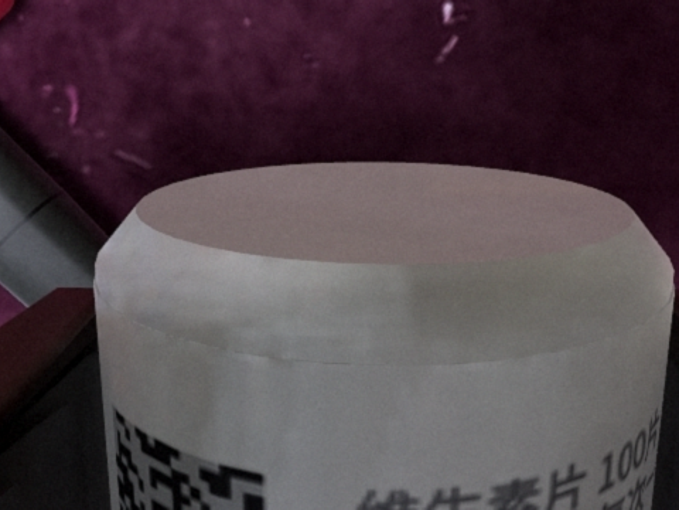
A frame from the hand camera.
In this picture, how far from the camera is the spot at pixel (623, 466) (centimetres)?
approximately 4.5 centimetres
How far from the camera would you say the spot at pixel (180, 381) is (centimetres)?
approximately 4.2 centimetres
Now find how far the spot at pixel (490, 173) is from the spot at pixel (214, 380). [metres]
approximately 0.032 metres
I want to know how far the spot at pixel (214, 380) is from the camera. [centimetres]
approximately 4.1 centimetres
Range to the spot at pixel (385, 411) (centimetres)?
approximately 3.9 centimetres
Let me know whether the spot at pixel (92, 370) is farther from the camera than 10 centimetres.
no
